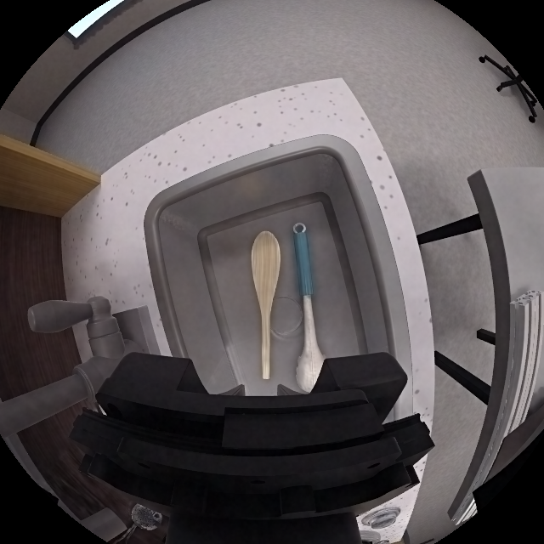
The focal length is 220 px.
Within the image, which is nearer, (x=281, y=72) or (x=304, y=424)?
(x=304, y=424)

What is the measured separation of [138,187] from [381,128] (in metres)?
0.932

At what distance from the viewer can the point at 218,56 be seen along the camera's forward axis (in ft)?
2.678

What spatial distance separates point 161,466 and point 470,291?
103.0cm

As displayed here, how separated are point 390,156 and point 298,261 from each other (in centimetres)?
79.0

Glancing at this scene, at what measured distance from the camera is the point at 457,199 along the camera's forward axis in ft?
2.090

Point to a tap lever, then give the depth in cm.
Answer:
(53,318), 8.7 cm

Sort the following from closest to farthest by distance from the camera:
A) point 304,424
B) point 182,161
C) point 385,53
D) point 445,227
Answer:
point 304,424 → point 182,161 → point 445,227 → point 385,53

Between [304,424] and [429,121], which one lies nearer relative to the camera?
[304,424]

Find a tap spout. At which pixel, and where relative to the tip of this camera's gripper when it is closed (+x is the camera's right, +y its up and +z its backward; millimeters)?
(65, 392), offset (-122, 10, 67)

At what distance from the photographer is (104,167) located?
3.050 feet

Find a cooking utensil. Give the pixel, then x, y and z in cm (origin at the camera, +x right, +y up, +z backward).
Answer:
(311, 359), at (3.7, -8.2, -19.2)

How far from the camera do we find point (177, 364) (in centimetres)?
4.5

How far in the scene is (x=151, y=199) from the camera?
16.8cm

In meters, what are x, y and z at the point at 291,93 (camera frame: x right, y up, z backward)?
(0.017, 0.158, -0.148)

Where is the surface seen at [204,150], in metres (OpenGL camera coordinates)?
(-0.058, 0.104, -0.160)

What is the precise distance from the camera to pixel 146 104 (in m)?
0.889

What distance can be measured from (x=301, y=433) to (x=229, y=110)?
220 millimetres

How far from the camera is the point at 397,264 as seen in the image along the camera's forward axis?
0.446ft

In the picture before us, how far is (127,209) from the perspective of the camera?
6.84 inches
